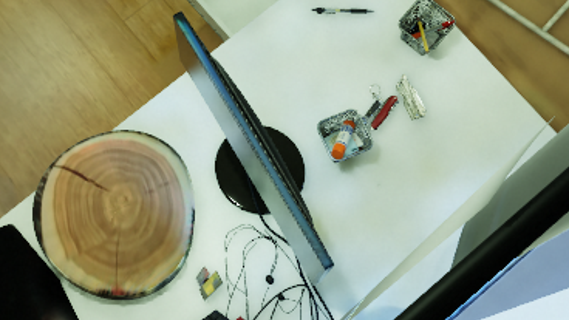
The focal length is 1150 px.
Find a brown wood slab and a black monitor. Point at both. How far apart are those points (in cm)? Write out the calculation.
Brown wood slab: at (91, 212), depth ~ 249.2 cm
Black monitor: at (268, 181), depth ~ 218.6 cm
Gap in the image plane ~ 36.7 cm
Depth gap = 249.2 - 218.6 = 30.6 cm
Distance = sqrt(gap in the image plane**2 + depth gap**2) = sqrt(36.7**2 + 30.6**2) = 47.8 cm
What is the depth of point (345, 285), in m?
2.474
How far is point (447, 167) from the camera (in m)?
2.535
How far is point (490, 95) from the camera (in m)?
2.578
